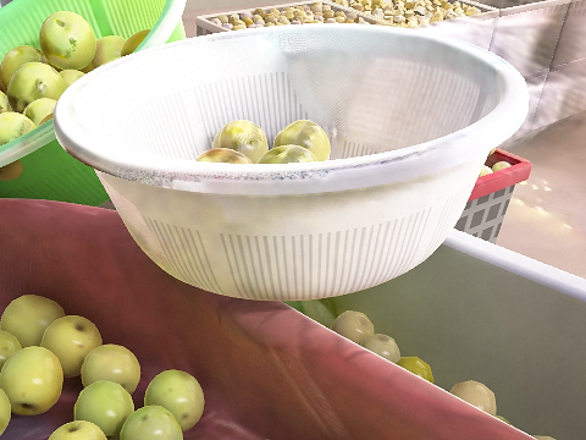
Query: From where this photo was taken, how far away is pixel x=50, y=61?
Result: ~61.6 centimetres
Query: Compare the depth of the plum at x=25, y=373 and the white plastic basket at x=402, y=106. Which is farther?
Result: the white plastic basket
Query: Range to pixel x=82, y=135?
Result: ~32.4 centimetres
